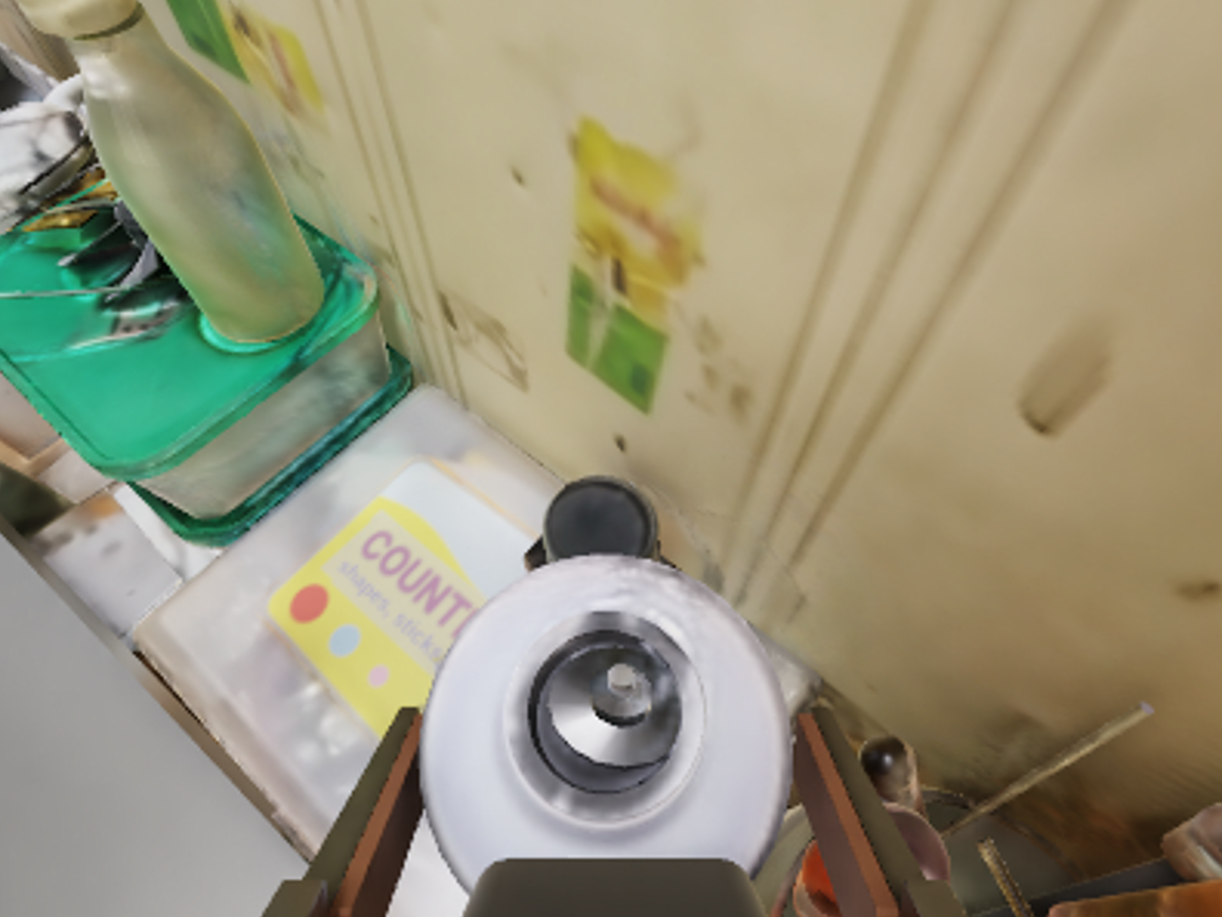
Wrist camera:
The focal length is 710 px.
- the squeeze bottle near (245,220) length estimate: 129 mm
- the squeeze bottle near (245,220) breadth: 52 mm
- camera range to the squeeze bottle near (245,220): 277 mm
